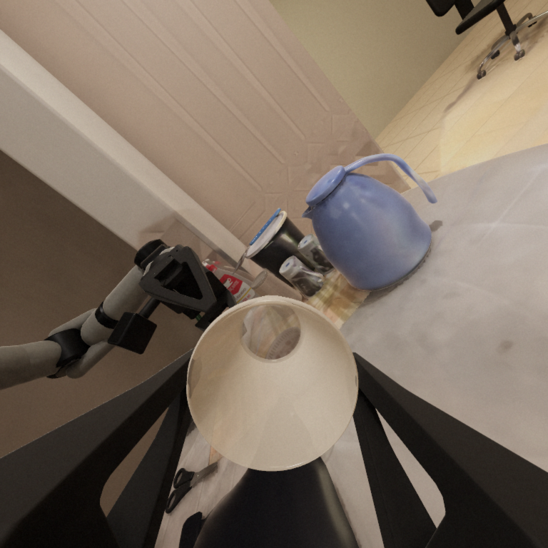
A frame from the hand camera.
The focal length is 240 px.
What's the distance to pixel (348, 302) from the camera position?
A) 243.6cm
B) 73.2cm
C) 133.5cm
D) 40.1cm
D) 40.1cm
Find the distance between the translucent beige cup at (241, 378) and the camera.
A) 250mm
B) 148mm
B) 148mm
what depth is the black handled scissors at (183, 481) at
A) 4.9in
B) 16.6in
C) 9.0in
B) 16.6in
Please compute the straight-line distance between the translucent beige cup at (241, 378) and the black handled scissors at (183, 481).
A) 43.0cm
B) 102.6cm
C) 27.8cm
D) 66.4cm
A) 43.0cm
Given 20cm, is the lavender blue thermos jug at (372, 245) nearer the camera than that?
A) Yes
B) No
B) No
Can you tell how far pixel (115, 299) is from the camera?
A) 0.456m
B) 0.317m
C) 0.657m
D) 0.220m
A) 0.456m
